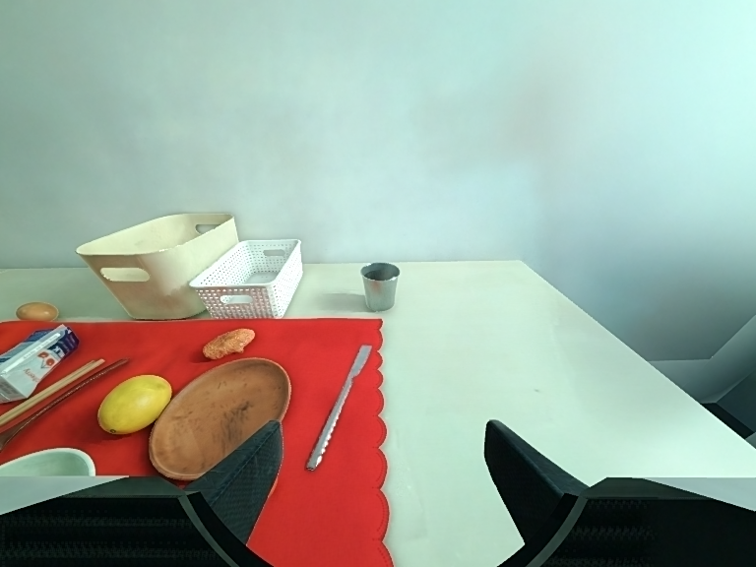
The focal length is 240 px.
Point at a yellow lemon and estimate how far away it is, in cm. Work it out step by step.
Location: (124, 410)
Opposite edges: (117, 386), (152, 422)
Apparent size = √((152 − 117)² + (422 − 386)²) = 50 px
Physical size ≈ 5.6 cm
Distance from the camera = focal length × physical size / apparent size = 240 × 5.6 / 50 = 26.9 cm
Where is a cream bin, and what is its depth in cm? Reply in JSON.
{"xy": [162, 279], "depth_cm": 41.3}
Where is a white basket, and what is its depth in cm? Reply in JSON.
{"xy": [257, 295], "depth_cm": 42.1}
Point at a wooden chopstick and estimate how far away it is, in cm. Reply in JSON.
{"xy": [42, 396], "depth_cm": 31.6}
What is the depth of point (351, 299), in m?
0.521
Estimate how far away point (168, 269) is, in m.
0.411
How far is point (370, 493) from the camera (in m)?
0.230
